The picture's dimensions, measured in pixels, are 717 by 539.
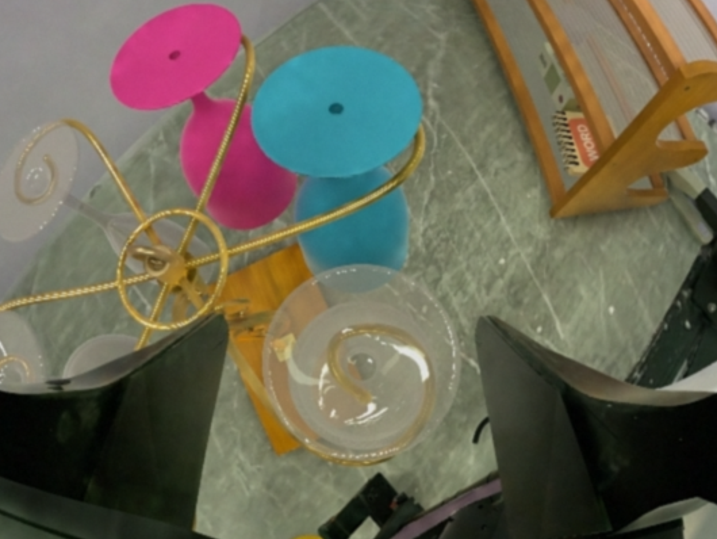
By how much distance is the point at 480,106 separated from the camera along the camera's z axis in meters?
0.564

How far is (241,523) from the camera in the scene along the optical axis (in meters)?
0.437

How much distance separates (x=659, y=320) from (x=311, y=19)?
67.0 cm

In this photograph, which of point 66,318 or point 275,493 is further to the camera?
point 66,318

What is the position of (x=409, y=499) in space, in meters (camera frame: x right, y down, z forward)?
(0.046, 0.207, 0.359)

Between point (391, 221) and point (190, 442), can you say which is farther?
point (391, 221)

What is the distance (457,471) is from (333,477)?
0.140 m

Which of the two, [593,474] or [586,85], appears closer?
[593,474]

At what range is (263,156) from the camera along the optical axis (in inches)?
11.15

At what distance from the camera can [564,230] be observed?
0.516 metres

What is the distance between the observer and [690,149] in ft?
1.151

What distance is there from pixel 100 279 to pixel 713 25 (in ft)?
2.443

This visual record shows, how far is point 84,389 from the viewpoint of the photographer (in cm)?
7.1

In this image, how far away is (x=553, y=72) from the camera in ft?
1.700

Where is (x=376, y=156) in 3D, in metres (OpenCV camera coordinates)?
(0.007, -0.046, 0.173)

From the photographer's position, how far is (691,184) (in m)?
0.473

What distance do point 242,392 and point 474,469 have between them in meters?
0.278
